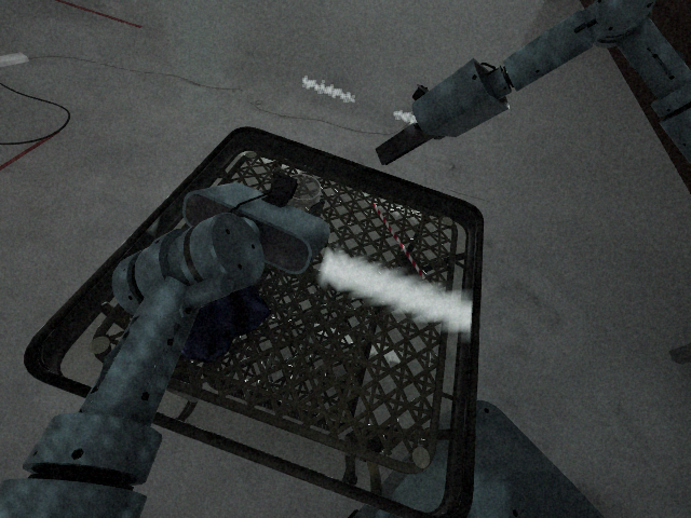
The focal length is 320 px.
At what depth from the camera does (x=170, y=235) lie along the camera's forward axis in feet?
0.691

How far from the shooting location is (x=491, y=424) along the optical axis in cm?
77.8

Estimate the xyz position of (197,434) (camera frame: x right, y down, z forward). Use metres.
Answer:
(-0.190, 0.224, 0.407)

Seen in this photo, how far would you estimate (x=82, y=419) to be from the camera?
0.438 feet

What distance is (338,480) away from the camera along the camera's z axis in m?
0.409

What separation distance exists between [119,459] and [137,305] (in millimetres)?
109

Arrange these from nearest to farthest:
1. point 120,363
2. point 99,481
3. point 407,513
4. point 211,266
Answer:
point 99,481, point 120,363, point 211,266, point 407,513

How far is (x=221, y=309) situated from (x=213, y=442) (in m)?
0.175

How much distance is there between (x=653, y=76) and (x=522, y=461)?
783 millimetres

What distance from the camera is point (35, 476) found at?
124mm

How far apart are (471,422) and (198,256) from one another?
0.470m

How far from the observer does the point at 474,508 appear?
0.672 m

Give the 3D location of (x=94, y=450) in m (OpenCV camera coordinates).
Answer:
(-0.101, 0.077, 0.128)

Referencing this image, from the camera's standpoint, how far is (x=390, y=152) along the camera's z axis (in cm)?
51.0

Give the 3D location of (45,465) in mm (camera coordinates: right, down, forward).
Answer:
(-133, 92, 141)

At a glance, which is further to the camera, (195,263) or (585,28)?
(585,28)

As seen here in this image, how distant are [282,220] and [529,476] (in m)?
0.817

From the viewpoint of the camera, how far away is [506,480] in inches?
28.11

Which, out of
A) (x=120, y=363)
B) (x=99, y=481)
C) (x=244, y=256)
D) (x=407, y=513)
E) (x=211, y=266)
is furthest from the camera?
(x=407, y=513)

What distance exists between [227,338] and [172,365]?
1.041 feet

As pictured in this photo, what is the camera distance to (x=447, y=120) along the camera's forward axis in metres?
0.395

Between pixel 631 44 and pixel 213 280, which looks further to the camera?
pixel 631 44

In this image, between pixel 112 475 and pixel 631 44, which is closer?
pixel 112 475
